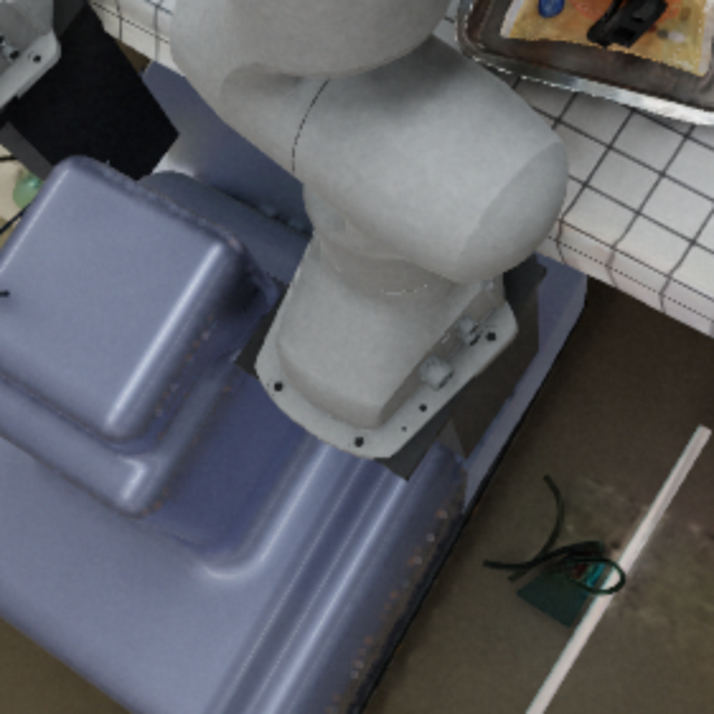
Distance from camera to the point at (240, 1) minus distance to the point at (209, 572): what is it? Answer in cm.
-80.3 cm
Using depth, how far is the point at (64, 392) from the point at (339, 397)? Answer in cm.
24.2 cm
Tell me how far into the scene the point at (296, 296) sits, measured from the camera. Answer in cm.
92.4 cm
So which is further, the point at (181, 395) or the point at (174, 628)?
The point at (174, 628)
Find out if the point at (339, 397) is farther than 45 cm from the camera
Yes
